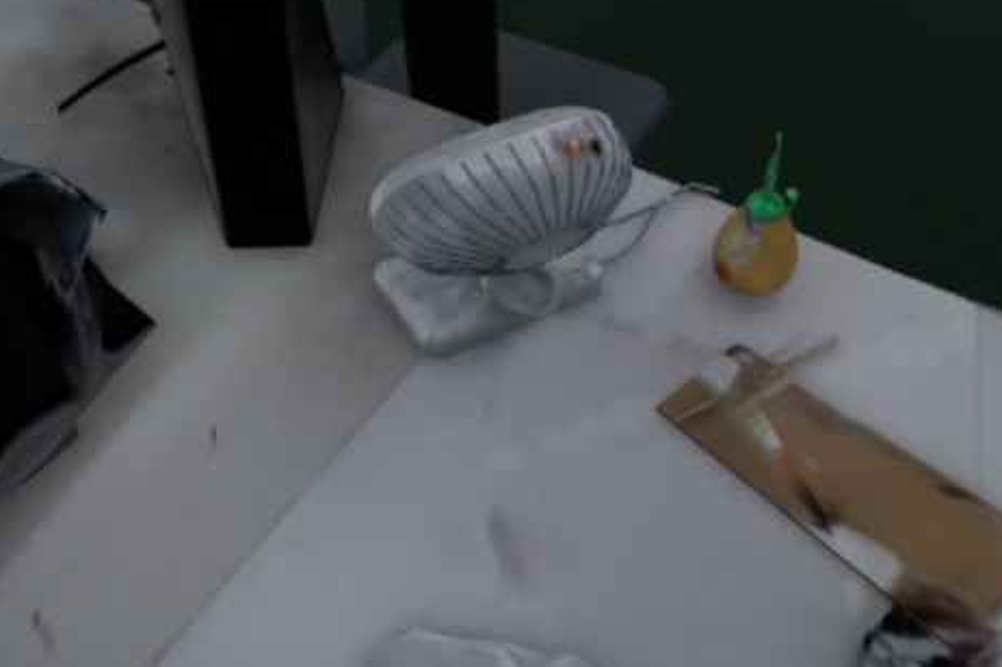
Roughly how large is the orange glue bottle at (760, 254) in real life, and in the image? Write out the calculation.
Physical size ≈ 6.2 cm
Edges: (712, 245), (798, 262)
Apparent size = √((798 − 712)² + (262 − 245)²) = 88 px
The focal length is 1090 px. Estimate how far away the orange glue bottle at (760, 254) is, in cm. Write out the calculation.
Depth = focal length × physical size / apparent size = 1090 × 6.2 / 88 = 76.8 cm
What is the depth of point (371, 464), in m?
0.72
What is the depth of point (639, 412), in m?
0.74
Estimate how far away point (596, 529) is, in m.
0.68
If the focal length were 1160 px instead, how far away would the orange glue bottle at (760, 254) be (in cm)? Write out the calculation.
Depth = focal length × physical size / apparent size = 1160 × 6.2 / 88 = 81.7 cm
